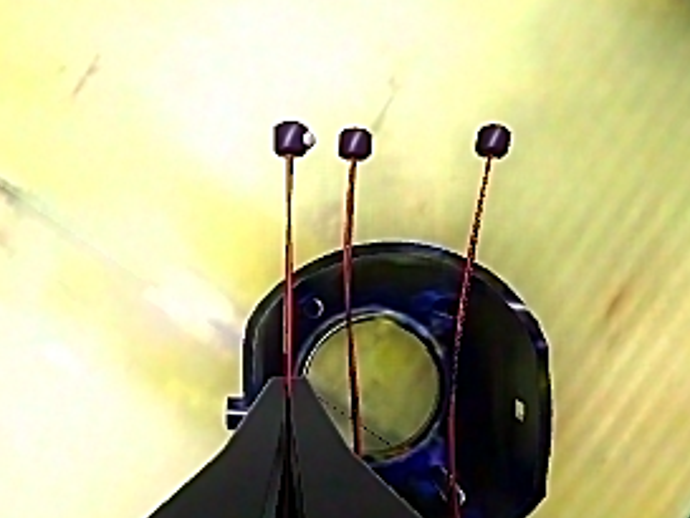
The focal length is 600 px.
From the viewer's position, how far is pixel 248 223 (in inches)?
5.74

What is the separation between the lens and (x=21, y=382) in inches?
5.51

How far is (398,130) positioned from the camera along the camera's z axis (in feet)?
0.49

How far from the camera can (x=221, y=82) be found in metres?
0.15

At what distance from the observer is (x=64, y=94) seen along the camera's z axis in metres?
0.14

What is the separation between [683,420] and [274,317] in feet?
0.35

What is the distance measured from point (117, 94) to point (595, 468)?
14.9 cm

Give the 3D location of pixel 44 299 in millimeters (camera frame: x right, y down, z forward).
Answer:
(-74, 10, 141)

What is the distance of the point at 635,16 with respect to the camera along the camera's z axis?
15.5 cm

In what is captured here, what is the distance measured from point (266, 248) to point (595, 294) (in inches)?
3.21

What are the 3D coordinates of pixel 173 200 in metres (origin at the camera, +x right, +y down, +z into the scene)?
(-0.042, -0.013, 0.145)

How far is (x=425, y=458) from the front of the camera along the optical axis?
0.467 ft

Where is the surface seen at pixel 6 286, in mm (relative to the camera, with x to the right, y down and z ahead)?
(-83, 7, 141)

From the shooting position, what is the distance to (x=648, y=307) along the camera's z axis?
153mm

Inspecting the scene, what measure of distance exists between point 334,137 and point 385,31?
28 mm

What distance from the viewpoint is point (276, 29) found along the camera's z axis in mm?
148
